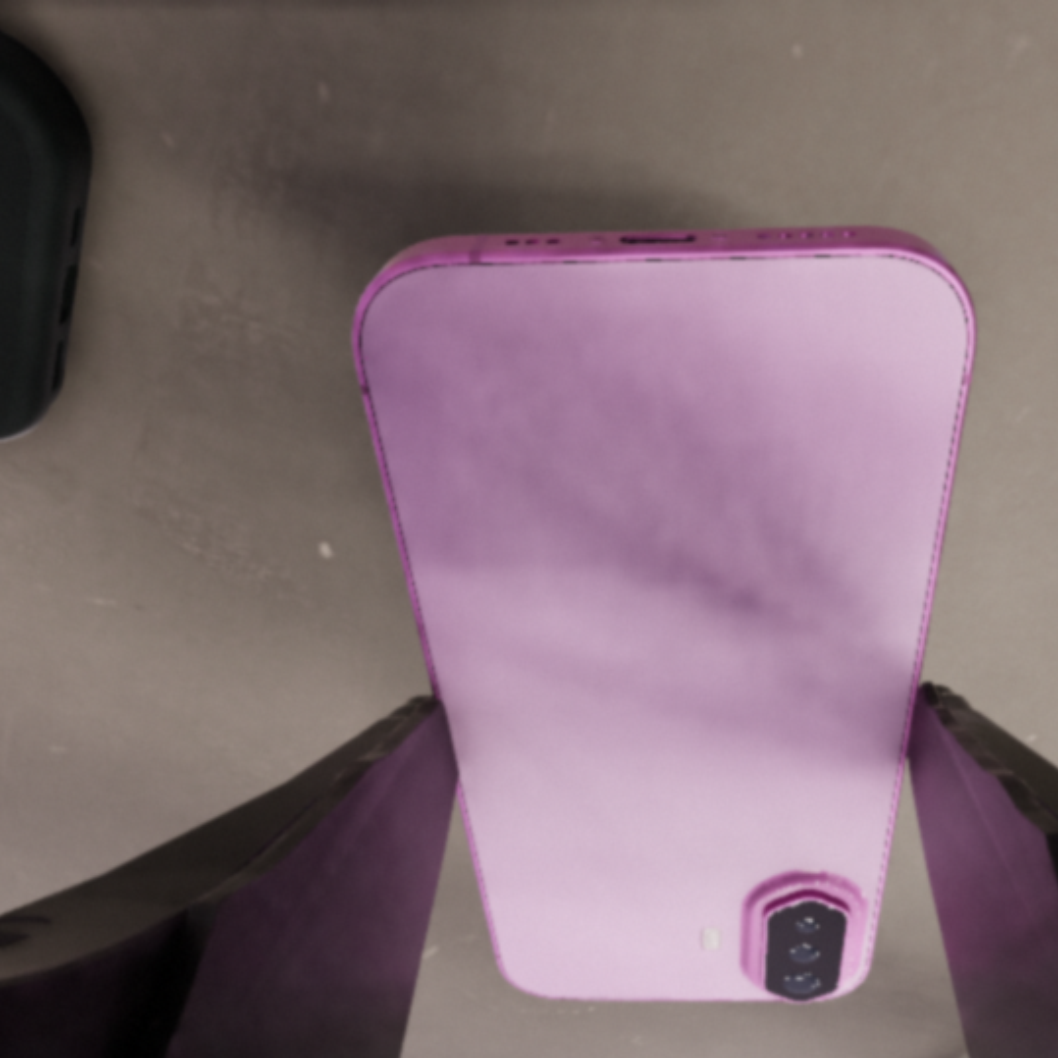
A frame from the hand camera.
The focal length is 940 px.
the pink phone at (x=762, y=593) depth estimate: 126 mm
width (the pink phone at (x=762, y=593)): 71 mm
